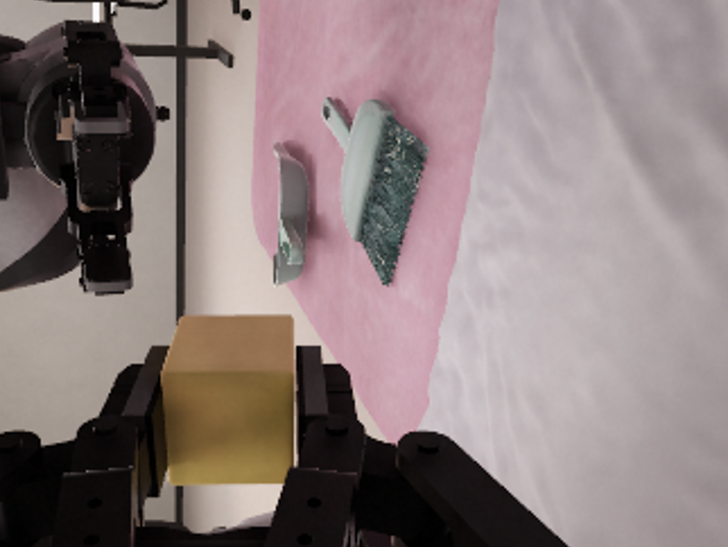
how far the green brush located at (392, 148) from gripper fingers 39.1 cm
